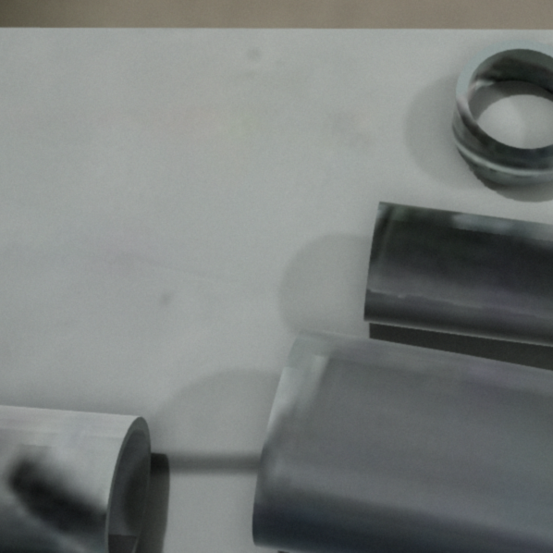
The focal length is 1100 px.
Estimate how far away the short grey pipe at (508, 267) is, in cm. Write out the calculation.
True span ≈ 2.1 cm
Edges: (499, 340), (515, 219)
Span in pixels = √((515 − 499)² + (340 − 219)²) = 122 px
Distance = focal length × true span ÷ span in pixels = 1100 × 2.1 ÷ 122 = 18.9 cm
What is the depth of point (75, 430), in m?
0.17
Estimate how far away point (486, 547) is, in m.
0.16
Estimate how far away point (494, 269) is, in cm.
18.8
